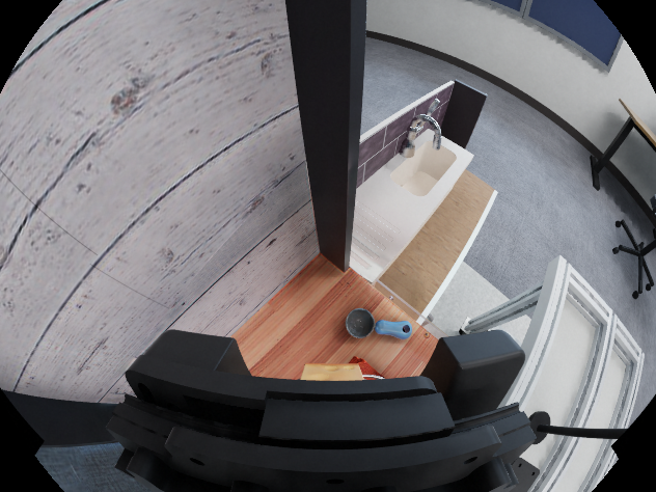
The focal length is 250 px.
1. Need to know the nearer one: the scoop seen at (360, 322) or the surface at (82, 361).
the surface at (82, 361)
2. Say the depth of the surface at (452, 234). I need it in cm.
49.6 centimeters
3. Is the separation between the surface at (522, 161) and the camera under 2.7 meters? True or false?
true
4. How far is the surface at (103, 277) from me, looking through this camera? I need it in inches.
4.2 inches
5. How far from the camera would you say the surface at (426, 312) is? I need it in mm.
420 millimeters
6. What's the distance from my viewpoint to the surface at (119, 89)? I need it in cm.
6.4 centimeters
